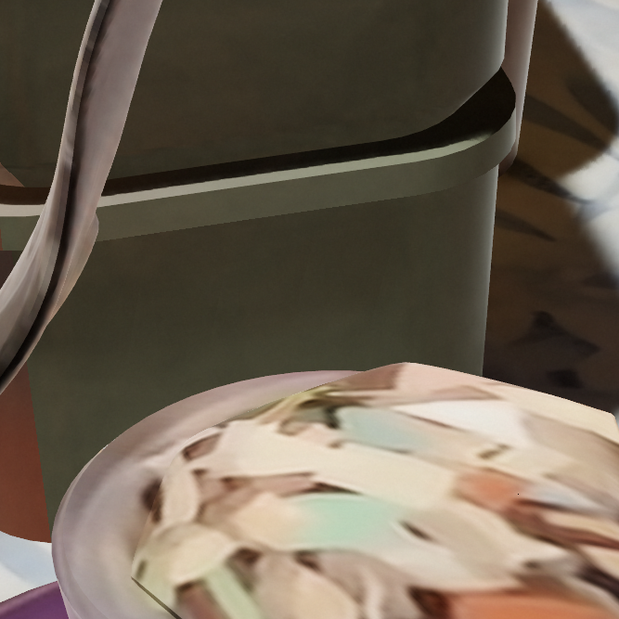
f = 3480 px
| depth of the point at [277, 599] | 50.9 cm |
| the point at [472, 555] distance from lens | 51.5 cm |
| the point at [241, 603] observed depth | 50.9 cm |
| spatial distance the point at [268, 432] to the point at [277, 599] | 4.4 cm |
| the point at [268, 432] depth value | 54.6 cm |
| the point at [500, 535] distance from viewpoint | 52.0 cm |
